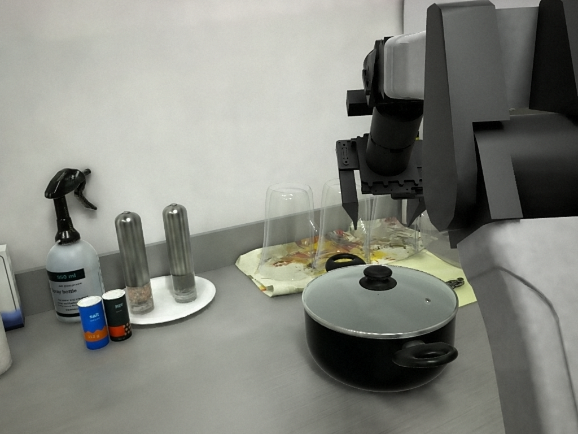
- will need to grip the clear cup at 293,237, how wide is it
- 0.140 m
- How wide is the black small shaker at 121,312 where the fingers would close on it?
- 0.040 m
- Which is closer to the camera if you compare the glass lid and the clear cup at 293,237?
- The glass lid
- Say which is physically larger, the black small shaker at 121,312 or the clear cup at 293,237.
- The clear cup
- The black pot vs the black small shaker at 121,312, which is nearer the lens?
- The black pot
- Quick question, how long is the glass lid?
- 0.241 m
